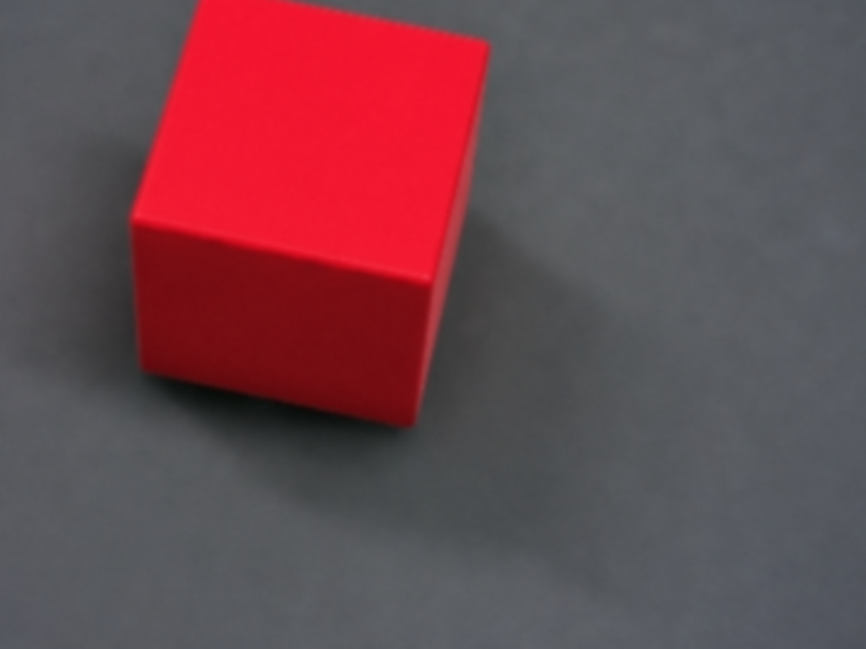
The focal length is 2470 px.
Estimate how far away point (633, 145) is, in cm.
34.2
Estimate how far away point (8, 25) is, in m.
0.347
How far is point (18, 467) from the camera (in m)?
0.312
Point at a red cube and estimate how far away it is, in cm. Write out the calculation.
Position in the image: (237, 230)
Edge pixels: (259, 394), (341, 12)
Apparent size = √((341 - 259)² + (394 - 12)²) = 391 px
Physical size ≈ 5.0 cm
Depth = focal length × physical size / apparent size = 2470 × 5.0 / 391 = 31.6 cm
